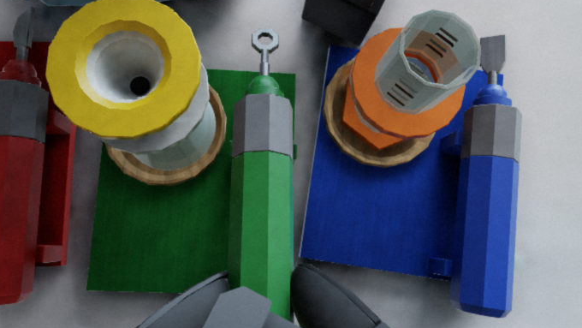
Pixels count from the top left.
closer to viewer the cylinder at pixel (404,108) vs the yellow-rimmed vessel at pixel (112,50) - The yellow-rimmed vessel
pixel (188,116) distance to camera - 0.134m
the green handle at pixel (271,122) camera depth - 0.138m
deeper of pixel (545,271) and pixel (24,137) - Pixel (545,271)
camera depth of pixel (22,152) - 0.148m
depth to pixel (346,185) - 0.180m
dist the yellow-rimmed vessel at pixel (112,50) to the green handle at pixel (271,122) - 0.051m
